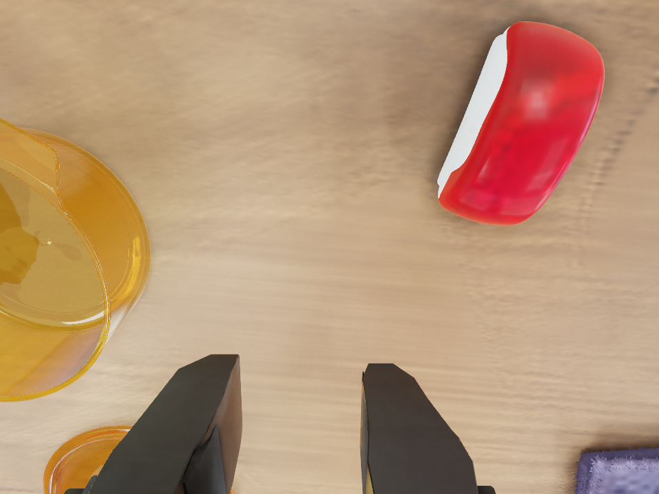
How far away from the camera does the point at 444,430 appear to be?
3.24 inches

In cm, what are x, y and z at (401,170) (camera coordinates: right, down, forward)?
(2.5, -2.6, 15.4)

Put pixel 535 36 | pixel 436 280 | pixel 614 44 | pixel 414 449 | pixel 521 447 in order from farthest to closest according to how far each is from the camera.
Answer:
pixel 521 447 → pixel 436 280 → pixel 614 44 → pixel 535 36 → pixel 414 449

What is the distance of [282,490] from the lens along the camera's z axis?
8.41 inches

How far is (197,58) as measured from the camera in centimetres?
14.2

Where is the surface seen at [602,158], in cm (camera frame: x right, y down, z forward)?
(9.1, -3.0, 15.1)

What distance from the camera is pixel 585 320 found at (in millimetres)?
175

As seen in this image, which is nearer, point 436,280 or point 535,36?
point 535,36

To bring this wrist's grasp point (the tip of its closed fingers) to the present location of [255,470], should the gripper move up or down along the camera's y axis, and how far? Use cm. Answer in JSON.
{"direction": "down", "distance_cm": 6.8}

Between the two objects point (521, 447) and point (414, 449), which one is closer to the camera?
point (414, 449)

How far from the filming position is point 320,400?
193 mm

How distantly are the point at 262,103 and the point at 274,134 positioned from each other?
0.034 feet

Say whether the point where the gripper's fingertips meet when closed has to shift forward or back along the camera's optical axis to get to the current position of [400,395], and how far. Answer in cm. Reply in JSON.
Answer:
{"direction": "back", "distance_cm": 1.9}

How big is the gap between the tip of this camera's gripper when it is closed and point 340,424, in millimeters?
96

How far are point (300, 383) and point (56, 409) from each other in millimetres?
108

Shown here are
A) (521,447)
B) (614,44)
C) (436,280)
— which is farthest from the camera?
(521,447)

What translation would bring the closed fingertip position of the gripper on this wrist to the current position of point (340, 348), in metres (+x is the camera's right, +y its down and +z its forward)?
(0.012, 0.006, 0.070)

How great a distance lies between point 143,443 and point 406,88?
121 mm

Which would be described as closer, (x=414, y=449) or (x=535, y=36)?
(x=414, y=449)

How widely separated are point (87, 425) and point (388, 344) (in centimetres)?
13.8

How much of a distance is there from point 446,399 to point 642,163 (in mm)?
115

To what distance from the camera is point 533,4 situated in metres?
0.134

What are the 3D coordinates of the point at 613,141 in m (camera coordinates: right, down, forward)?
(0.094, -0.035, 0.149)

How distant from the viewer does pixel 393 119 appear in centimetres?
14.8

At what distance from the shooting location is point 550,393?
189mm

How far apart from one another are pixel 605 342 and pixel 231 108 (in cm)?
16.7

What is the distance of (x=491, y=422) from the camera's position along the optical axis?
0.642 feet
